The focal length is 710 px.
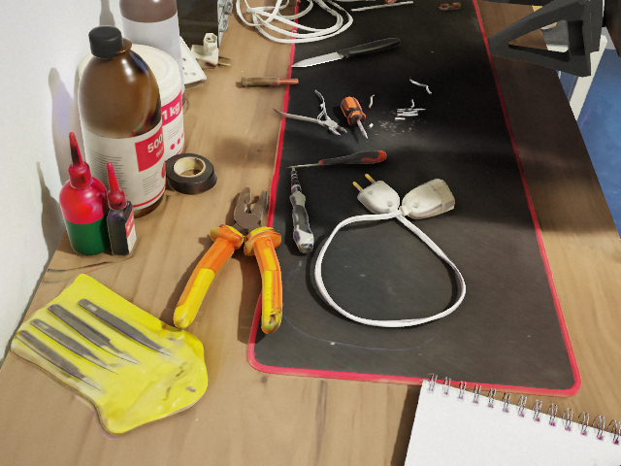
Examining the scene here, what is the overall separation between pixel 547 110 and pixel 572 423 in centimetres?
51.5

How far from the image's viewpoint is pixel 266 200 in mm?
795

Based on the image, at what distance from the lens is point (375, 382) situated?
63.6 centimetres

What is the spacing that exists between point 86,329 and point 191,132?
0.33 meters

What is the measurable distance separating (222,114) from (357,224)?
264 mm

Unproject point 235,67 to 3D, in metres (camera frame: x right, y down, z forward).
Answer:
(-0.107, -0.236, 1.012)

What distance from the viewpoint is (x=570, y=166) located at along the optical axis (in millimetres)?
888

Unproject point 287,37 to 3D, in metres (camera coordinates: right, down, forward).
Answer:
(-0.035, -0.299, 1.084)

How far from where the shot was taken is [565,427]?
0.59 m

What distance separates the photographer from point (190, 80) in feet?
3.11

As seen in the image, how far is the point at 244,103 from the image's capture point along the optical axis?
3.107 feet

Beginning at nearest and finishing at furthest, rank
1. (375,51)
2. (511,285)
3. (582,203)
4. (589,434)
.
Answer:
(589,434), (511,285), (582,203), (375,51)

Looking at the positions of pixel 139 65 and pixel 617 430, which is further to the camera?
pixel 139 65

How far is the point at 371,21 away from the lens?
1.13 metres

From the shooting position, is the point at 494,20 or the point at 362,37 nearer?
the point at 362,37

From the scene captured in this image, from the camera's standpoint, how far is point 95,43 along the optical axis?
2.132ft

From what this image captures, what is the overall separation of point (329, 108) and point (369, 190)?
19.2 centimetres

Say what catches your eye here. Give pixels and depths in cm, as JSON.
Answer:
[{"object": "white extension cord", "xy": [381, 194], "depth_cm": 79.7}, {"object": "orange screwdriver", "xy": [357, 119], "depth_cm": 90.5}, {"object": "spiral notebook", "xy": [439, 417], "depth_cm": 59.5}, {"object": "yellow tool pouch", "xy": [122, 347], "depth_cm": 64.2}, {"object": "white plug adapter", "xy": [204, 59], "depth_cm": 99.3}]
